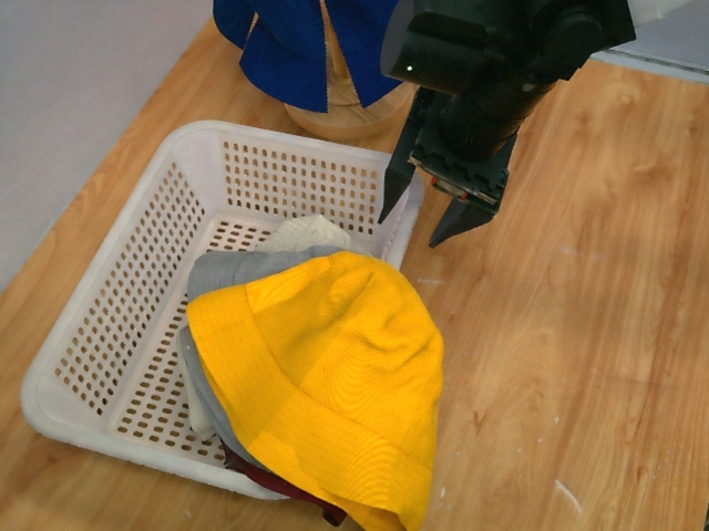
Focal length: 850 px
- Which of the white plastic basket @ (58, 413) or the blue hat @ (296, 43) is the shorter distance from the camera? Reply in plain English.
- The white plastic basket sits closer.
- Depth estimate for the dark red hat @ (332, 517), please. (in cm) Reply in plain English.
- About 63.6cm.
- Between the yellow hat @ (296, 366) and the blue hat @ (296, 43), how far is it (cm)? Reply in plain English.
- Straight line: 35.6cm.
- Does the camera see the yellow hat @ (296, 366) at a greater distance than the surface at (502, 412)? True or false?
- False.
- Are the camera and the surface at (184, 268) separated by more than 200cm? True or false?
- False.
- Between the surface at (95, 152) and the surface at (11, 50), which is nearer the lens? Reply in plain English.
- The surface at (11, 50), it seems.
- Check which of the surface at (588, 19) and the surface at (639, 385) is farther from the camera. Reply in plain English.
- The surface at (639, 385) is farther.
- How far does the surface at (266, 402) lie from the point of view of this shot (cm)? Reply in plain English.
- It's 67.1cm away.
